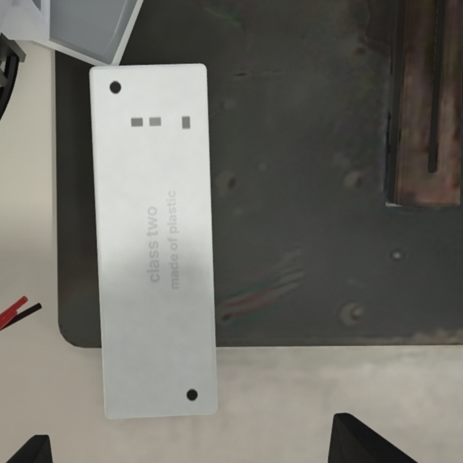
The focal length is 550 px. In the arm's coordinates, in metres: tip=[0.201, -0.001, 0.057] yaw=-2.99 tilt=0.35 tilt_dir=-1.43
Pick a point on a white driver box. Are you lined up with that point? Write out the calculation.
White driver box: pixel (154, 375)
Spot straight below the gripper: (184, 385)
Gap right in the image ≈ -0.009 m
Gap up in the image ≈ 0.003 m
Image right, in the arm's axes = (cos(yaw), sin(yaw)) = (cos(-2.99), sin(-2.99)) = (-0.989, -0.151)
Image up, in the arm's axes = (-sin(yaw), cos(yaw)) = (0.151, -0.989)
Move = gap right × image right + gap up × image up = -0.009 × (-0.989, -0.151) + 0.003 × (0.151, -0.989) = (0.009, -0.002) m
Goal = tip + move = (0.201, -0.001) + (0.009, -0.002) = (0.210, -0.003) m
Length of the move = √(0.009² + (-0.002)²) = 0.009 m
Lined up (within 0.02 m)? 0.009 < 0.02, so yes
